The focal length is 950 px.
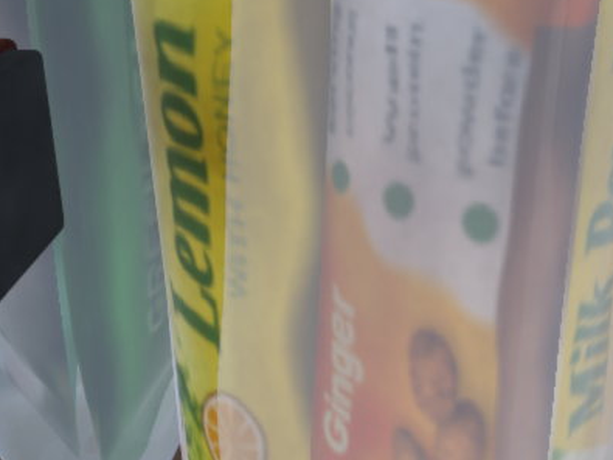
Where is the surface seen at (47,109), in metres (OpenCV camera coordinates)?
(-0.026, -0.012, 0.099)

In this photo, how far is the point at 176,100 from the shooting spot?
0.141 m

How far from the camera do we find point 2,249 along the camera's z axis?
0.296 ft

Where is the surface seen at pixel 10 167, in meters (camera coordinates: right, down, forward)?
(-0.027, -0.006, 0.091)

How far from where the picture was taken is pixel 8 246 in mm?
92

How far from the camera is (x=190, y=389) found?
0.166m

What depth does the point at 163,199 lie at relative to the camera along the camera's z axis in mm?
154

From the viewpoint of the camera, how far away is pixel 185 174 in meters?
0.145

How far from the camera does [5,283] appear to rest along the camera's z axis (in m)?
0.091

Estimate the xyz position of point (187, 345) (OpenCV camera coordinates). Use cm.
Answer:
(-1.9, 1.9, 16.2)

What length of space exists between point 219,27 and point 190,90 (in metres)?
0.012

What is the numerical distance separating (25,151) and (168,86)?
0.161ft

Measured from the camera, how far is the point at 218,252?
146mm

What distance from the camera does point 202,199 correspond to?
14.4 centimetres
